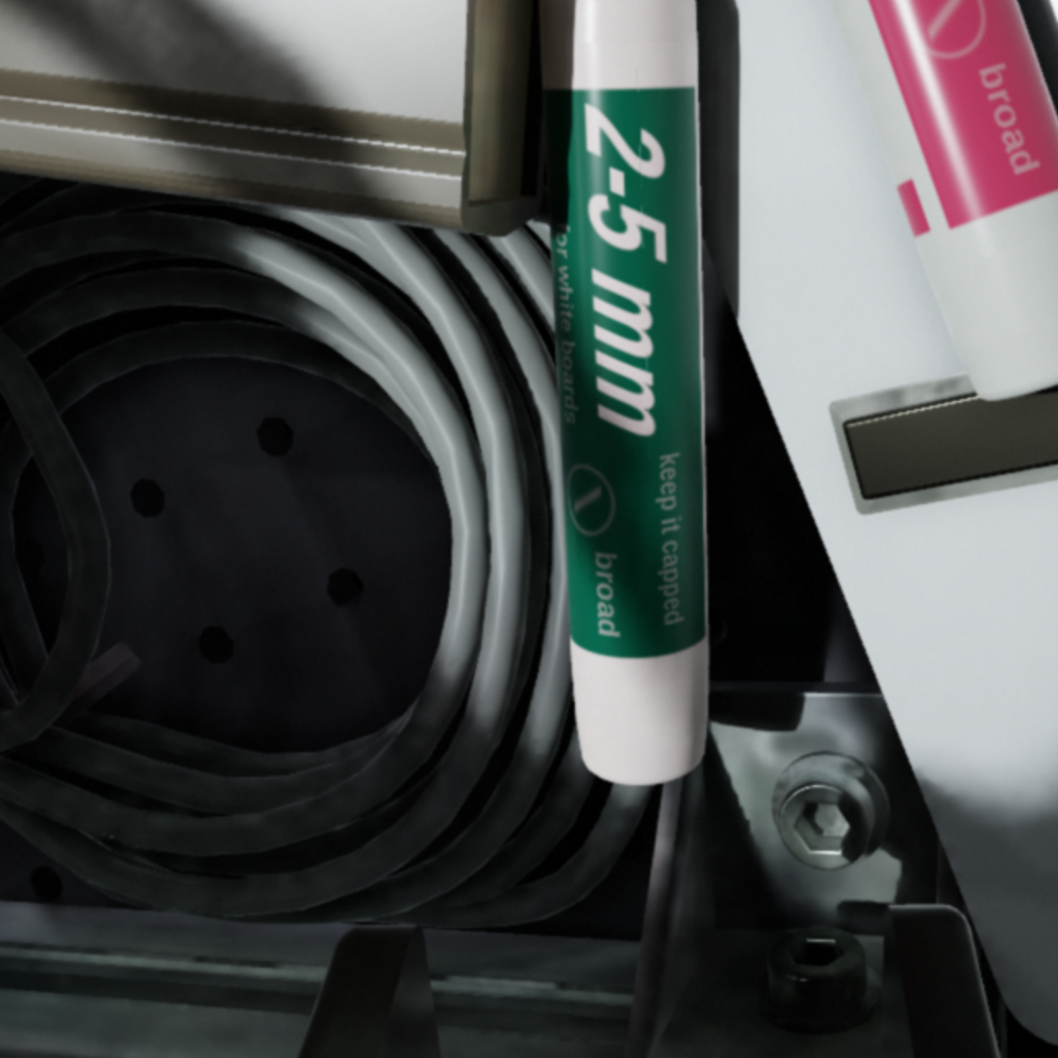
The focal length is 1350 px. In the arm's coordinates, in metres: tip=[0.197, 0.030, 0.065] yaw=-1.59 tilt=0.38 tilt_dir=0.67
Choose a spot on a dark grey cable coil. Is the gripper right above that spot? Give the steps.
Dark grey cable coil: pixel (485, 700)
Going straight down, the gripper lands at: (809, 711)
Error right in the picture ≈ -0.039 m
Error up in the picture ≈ 0.005 m
Picture right, in the arm's axes = (cos(yaw), sin(yaw)) = (cos(-1.59), sin(-1.59)) = (-0.019, -1.000)
Picture up, in the arm's axes = (-sin(yaw), cos(yaw)) = (1.000, -0.019)
Move = error right × picture right + error up × picture up = -0.039 × (-0.019, -1.000) + 0.005 × (1.000, -0.019) = (0.006, 0.039) m
New position = tip + move = (0.197, 0.030) + (0.006, 0.039) = (0.203, 0.069) m
Length of the move = √(0.006² + 0.039²) = 0.039 m
Lined up (within 0.02 m)? 0.039 ≥ 0.02, so no
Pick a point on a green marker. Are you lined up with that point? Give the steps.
Green marker: pixel (630, 393)
Going straight down, the gripper lands at: (809, 711)
Error right in the picture ≈ -0.015 m
Error up in the picture ≈ 0.048 m
Picture right, in the arm's axes = (cos(yaw), sin(yaw)) = (cos(-1.59), sin(-1.59)) = (-0.019, -1.000)
Picture up, in the arm's axes = (-sin(yaw), cos(yaw)) = (1.000, -0.019)
Move = error right × picture right + error up × picture up = -0.015 × (-0.019, -1.000) + 0.048 × (1.000, -0.019) = (0.048, 0.014) m
New position = tip + move = (0.197, 0.030) + (0.048, 0.014) = (0.245, 0.044) m
Length of the move = √(0.048² + 0.014²) = 0.050 m
Lined up (within 0.02 m)? 0.050 ≥ 0.02, so no
